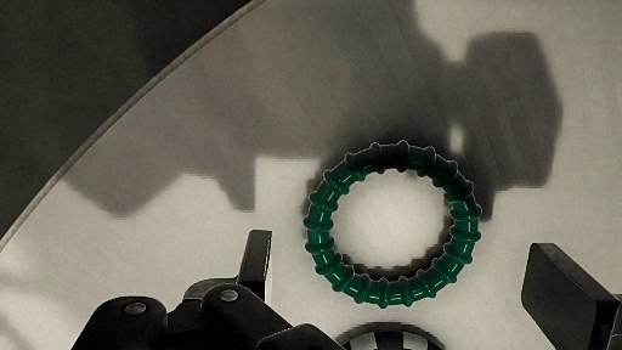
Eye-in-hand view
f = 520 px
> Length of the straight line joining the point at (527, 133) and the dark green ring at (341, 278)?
3.3 inches
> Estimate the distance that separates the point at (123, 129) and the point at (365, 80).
3.4 inches
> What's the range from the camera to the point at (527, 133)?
7.2 inches
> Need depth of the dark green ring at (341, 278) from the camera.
7.4 inches
